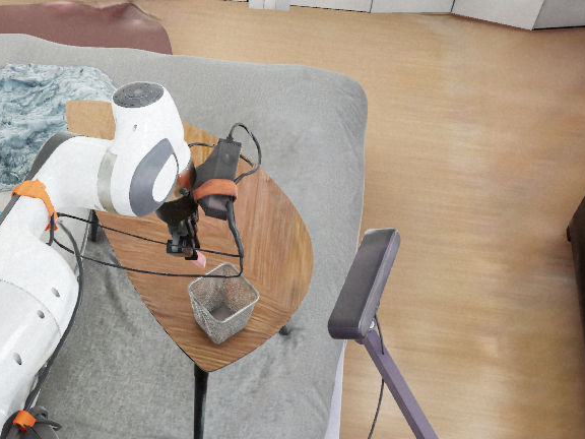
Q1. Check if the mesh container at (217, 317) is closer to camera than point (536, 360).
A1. Yep

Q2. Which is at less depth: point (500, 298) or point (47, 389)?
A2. point (47, 389)

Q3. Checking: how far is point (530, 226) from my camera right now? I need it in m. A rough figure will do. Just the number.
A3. 2.8

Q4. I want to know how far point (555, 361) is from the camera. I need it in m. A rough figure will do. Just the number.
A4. 2.5

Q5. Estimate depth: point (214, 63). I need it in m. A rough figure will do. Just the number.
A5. 2.5

